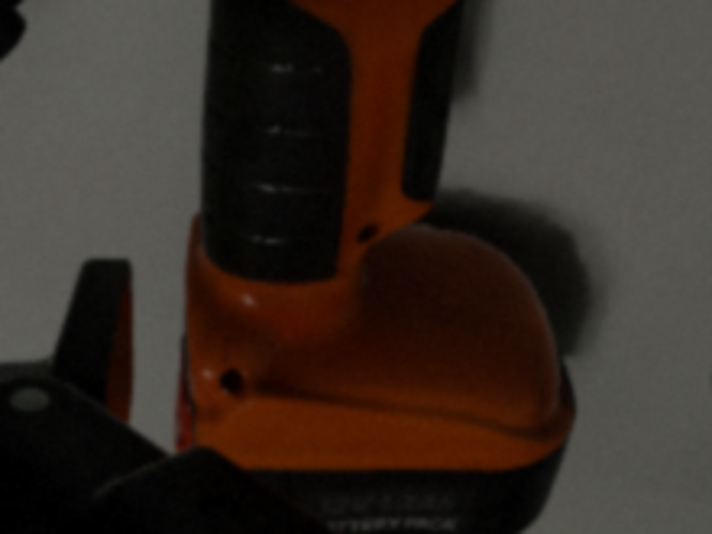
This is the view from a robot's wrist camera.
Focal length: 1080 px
Prompt: Depth estimate for point (658, 244), please. Answer in centimeters. Use a full sentence.
Response: The depth at point (658, 244) is 33.3 cm.

Prompt: Based on this photo, what's the distance between point (24, 163) and point (318, 477)? Answer in centimeters. Use a full sentence.
Response: A string stretched from point (24, 163) to point (318, 477) would measure 13.0 cm.

Prompt: Depth of point (678, 474) from the viewer? Answer in centimeters. Use a full sentence.
Response: Point (678, 474) appears at a camera distance of 41.4 cm.

Prompt: What is the Euclidean distance between point (678, 474) and point (82, 331)? Answer in centimeters. Use a full sentence.
Response: Between point (678, 474) and point (82, 331), the distance is 32.6 cm.

Prompt: How far is point (318, 477) from where the picture was taken? Answer in centimeters. Use a full sentence.
Response: Point (318, 477) is at a depth of 28.7 cm.

Prompt: camera to point (82, 331) distance pls
Answer in centimeters. Use a full sentence.
Response: Point (82, 331) appears at a camera distance of 12.8 cm.

Prompt: Please tell me the depth of point (610, 409) as seen from the camera. Answer in centimeters. Use a full sentence.
Response: Seen from the camera, point (610, 409) lies at a depth of 39.0 cm.

Prompt: Give the depth of point (331, 250) relative to the camera. Answer in centimeters. Use a full sentence.
Response: The distance between the lens and point (331, 250) is 26.2 cm.

